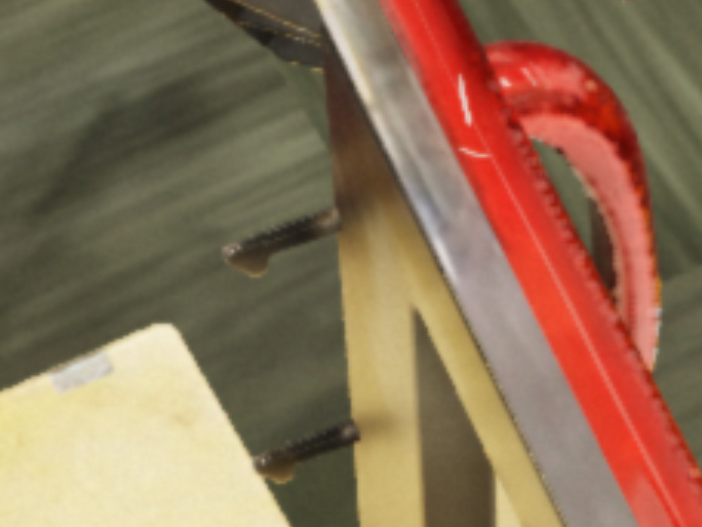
Operator: Say how much deeper pixel (254, 195) sits than pixel (38, 389). Measure in meters. Leave out the unit.
Robot: 0.92
Operator: Say how much deeper pixel (241, 174) sits than pixel (583, 167). Measure in meters. Leave out the unit.
Robot: 1.18
Operator: How far does pixel (580, 16) lie from the point of view of this shot in meters? Leave out the unit.
Robot: 2.04
Operator: Would you say pixel (26, 214) lies more than 4 m from where the camera is? Answer yes or no.
Robot: No.
